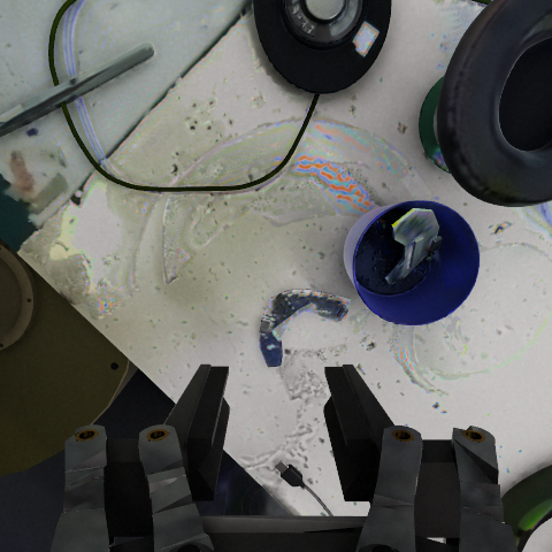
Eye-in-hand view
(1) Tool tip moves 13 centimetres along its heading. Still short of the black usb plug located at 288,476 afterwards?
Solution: no
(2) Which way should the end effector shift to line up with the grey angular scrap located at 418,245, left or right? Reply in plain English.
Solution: Right, I think.
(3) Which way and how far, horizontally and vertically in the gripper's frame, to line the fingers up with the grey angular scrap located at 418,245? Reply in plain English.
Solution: Move 7.8 centimetres right and 5.4 centimetres up.
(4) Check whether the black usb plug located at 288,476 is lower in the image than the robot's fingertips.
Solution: Yes.
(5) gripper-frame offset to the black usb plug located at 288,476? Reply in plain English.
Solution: It's 0.9 centimetres right, 10.5 centimetres down and 8.4 centimetres forward in the gripper's frame.
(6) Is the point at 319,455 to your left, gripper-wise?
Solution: no
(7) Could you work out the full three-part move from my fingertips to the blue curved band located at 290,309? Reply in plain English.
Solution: 1.0 centimetres right, 1.0 centimetres up and 9.0 centimetres forward.
